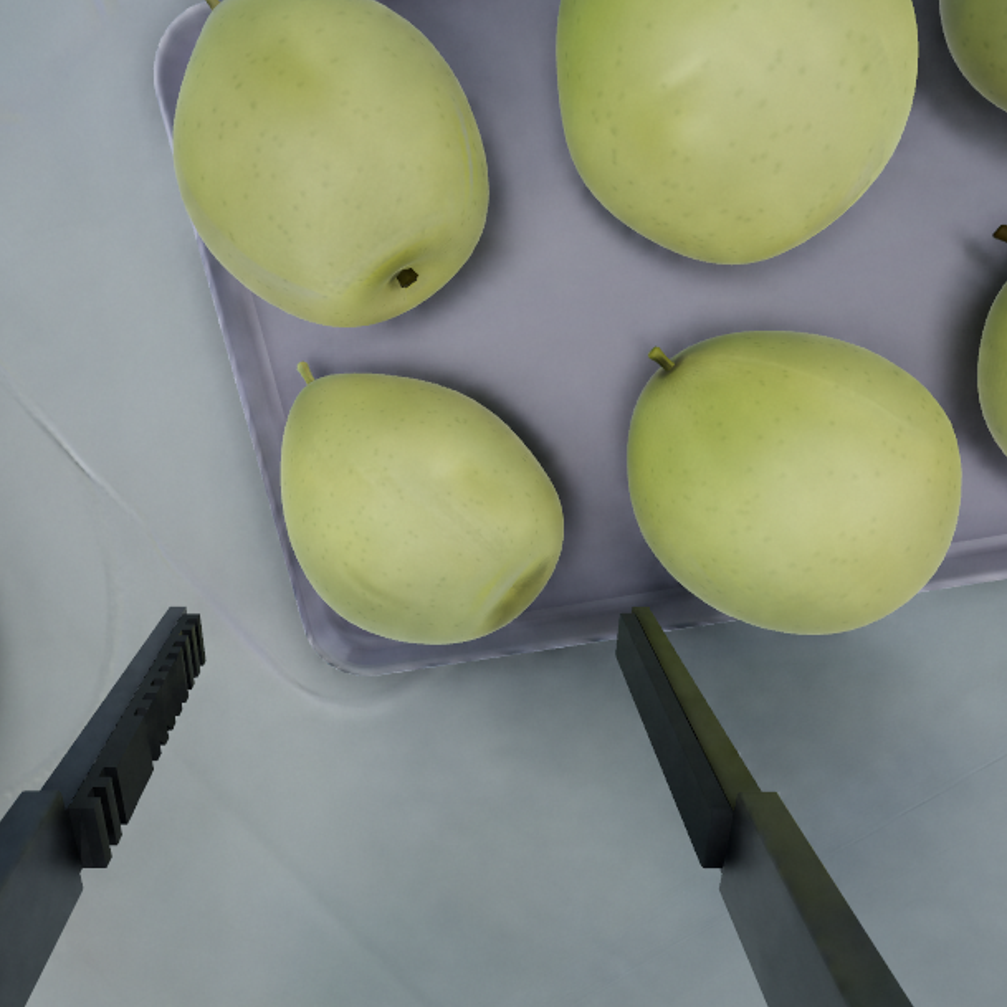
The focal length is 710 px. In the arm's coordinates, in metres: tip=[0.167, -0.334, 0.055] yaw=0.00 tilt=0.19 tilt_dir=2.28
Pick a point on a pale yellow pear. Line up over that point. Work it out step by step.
Pale yellow pear: pixel (319, 194)
Spot straight below the gripper: (419, 602)
Offset right in the image ≈ -0.021 m
Offset up in the image ≈ 0.094 m
Image right, in the arm's axes = (cos(yaw), sin(yaw)) = (cos(0.00), sin(0.00)) = (1.000, 0.000)
Image up, in the arm's axes = (-sin(yaw), cos(yaw)) = (0.000, 1.000)
Move = offset right × image right + offset up × image up = -0.021 × (1.000, 0.000) + 0.094 × (0.000, 1.000) = (-0.021, 0.094) m
Target = tip + move = (0.167, -0.334) + (-0.021, 0.094) = (0.146, -0.240) m
Distance to move = √((-0.021)² + 0.094²) = 0.096 m
Already lined up (within 0.02 m)? 0.096 ≥ 0.02, so no
